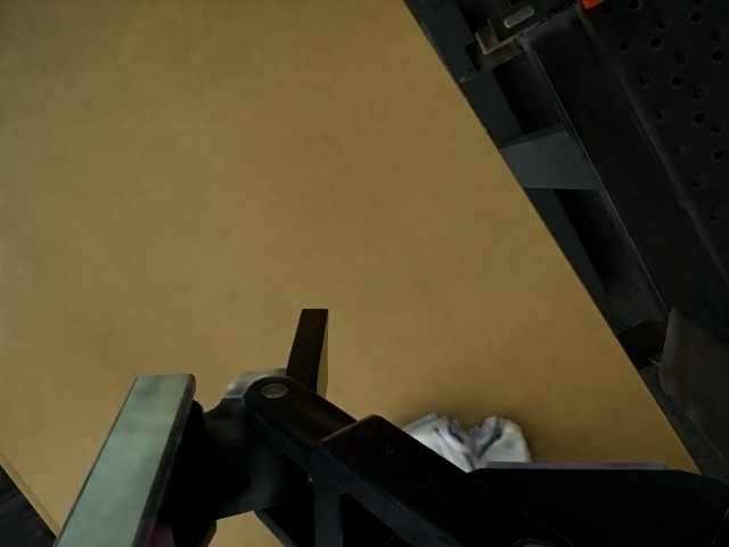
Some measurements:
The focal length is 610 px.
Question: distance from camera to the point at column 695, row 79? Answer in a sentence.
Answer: Along the camera's viewing axis, the point at column 695, row 79 is 387mm out.

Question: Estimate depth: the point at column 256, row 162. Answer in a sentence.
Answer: From the look of it, the point at column 256, row 162 is 435mm from the camera.

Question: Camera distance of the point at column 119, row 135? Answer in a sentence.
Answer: From the viewpoint of this photo, the point at column 119, row 135 is 437mm away.

